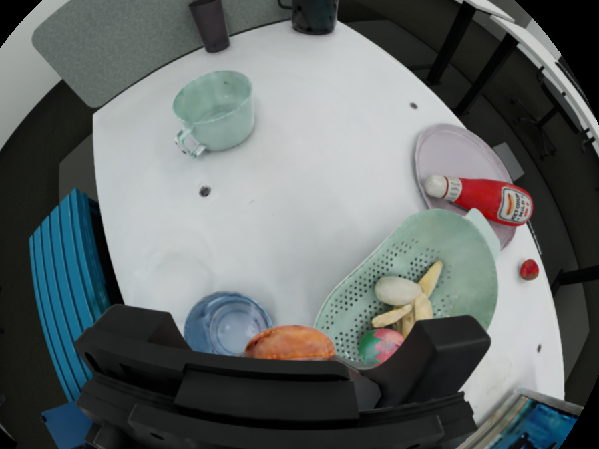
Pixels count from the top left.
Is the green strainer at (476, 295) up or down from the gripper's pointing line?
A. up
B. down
B
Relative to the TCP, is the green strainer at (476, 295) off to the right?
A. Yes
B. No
A
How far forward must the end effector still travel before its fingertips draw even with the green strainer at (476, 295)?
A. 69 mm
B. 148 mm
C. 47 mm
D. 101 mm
D
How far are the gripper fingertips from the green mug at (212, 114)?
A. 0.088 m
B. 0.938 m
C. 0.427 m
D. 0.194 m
C
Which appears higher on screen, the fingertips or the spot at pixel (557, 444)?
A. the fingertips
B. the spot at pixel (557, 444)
A
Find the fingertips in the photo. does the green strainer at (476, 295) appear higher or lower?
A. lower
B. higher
B
